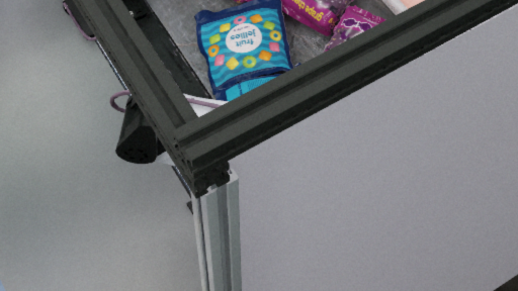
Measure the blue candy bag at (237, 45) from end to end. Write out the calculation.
Real size ≈ 17.5 cm
Opposite edges: (201, 53), (287, 36)
Size in pixels = √((287 − 201)² + (53 − 36)²) = 88 px
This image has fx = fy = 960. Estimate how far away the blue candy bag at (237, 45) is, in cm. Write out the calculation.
Distance from the camera = focal length × real size ÷ size in pixels = 960 × 17.5 ÷ 88 = 190.9 cm
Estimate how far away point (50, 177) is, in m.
1.767
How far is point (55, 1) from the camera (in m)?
2.002
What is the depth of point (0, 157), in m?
1.785
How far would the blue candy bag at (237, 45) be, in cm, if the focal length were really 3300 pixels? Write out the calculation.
Distance from the camera = focal length × real size ÷ size in pixels = 3300 × 17.5 ÷ 88 = 656.2 cm
